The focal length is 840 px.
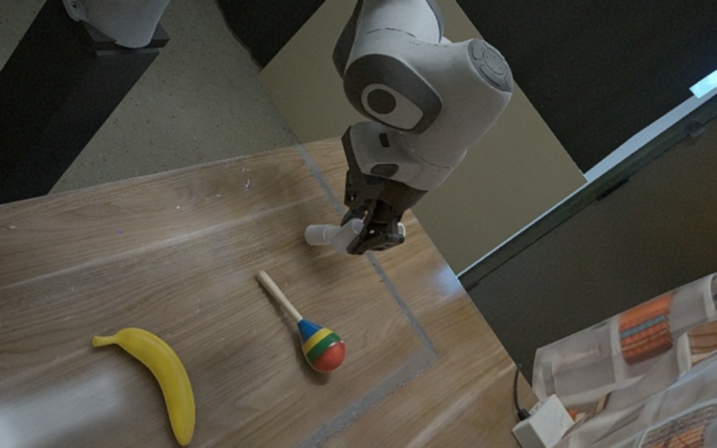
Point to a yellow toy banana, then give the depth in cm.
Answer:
(182, 410), 103.9 cm

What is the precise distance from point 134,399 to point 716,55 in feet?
6.68

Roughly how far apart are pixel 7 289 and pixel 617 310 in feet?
7.25

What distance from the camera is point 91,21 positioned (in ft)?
4.41

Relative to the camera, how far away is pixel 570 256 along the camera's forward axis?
2.84 m

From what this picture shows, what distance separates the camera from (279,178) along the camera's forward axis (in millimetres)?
1492

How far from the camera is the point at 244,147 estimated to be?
2.97 m

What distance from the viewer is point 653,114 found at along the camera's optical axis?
254.9 cm

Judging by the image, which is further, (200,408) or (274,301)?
(274,301)

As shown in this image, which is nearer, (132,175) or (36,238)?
(36,238)

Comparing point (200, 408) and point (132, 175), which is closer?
point (200, 408)

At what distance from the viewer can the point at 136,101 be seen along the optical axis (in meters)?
2.72

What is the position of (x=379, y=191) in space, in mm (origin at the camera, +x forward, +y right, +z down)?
(983, 25, -38)

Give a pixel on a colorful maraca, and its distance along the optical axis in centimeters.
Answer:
(316, 339), 125.2 centimeters

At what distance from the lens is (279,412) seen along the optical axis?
118.4cm

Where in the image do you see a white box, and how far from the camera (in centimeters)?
(535, 429), 150.4 centimeters

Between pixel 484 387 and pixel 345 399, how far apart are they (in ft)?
1.21

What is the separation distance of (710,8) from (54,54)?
1848 mm

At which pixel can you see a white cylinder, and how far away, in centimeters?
[341, 245], 113.1 centimeters

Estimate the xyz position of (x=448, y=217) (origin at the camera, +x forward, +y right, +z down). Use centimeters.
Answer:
(295.9, 31.8, -2.5)

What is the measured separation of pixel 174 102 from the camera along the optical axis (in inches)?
112.09
